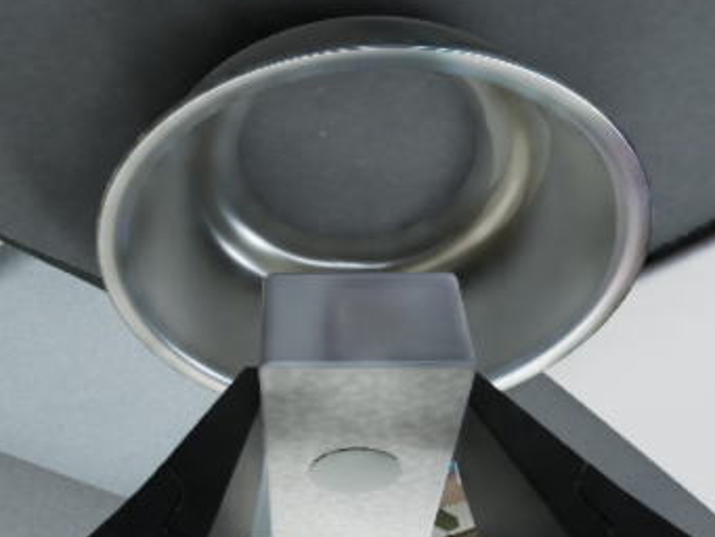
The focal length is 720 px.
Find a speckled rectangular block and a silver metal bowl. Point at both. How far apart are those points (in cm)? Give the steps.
Speckled rectangular block: pixel (347, 380), depth ≈ 12.0 cm
Silver metal bowl: pixel (556, 198), depth ≈ 19.6 cm
Offset in the image plane ≈ 6.9 cm
Depth offset = 19.6 - 12.0 = 7.6 cm
Straight-line distance = √(offset in the image plane² + depth offset²) = √(6.9² + 7.6²) = 10.3 cm
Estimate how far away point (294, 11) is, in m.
0.18
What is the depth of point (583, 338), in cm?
19.0
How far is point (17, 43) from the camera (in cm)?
18.3
